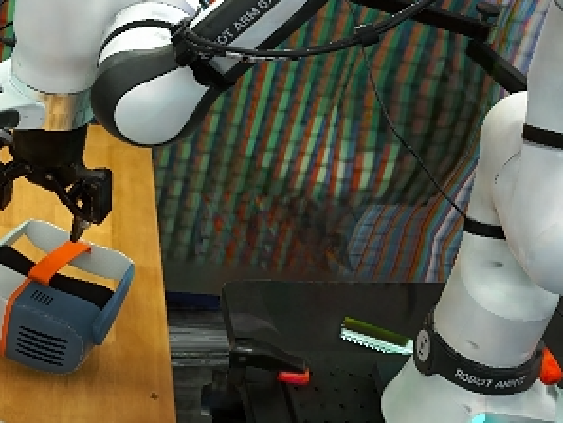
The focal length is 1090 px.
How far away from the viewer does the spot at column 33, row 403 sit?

119.6 centimeters

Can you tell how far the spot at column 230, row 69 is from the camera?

91.6 centimeters

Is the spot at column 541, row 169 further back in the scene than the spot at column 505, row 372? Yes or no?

no

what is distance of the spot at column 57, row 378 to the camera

123.5 centimeters

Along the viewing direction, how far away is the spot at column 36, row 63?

99.0 centimeters

